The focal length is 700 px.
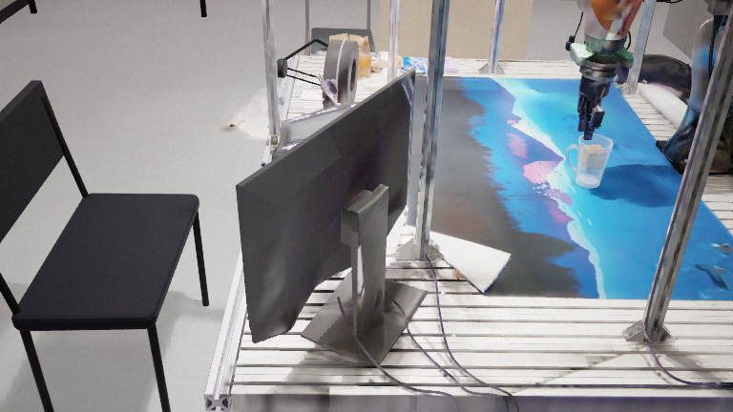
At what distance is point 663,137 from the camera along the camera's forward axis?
87.81 inches

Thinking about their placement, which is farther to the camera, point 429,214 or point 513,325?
point 429,214

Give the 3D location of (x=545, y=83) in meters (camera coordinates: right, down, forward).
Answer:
(0.664, -0.455, 2.597)

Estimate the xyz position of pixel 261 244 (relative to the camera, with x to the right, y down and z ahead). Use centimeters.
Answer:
(-16.3, 6.0, 109.5)

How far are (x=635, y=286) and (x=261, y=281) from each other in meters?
0.887

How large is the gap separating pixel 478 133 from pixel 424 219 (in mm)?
721

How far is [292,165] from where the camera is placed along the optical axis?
1116mm

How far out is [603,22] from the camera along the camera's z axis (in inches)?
65.86

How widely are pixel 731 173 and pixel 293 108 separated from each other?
136.5cm

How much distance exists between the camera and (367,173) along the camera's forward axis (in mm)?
1334

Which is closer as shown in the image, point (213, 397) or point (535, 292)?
point (213, 397)

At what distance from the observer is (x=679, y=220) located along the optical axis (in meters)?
1.263

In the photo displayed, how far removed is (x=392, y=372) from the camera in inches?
52.05

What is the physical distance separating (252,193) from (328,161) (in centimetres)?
19.6

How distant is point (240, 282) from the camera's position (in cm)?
156.5

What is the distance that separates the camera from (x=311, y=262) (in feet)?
4.042

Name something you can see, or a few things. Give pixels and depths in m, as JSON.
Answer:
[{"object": "black computer monitor", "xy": [326, 185], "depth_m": 1.203}, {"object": "clear cup", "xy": [588, 175], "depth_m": 1.906}, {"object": "rolled white sheet", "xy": [670, 106], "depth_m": 2.331}]

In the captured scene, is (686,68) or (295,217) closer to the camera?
(295,217)
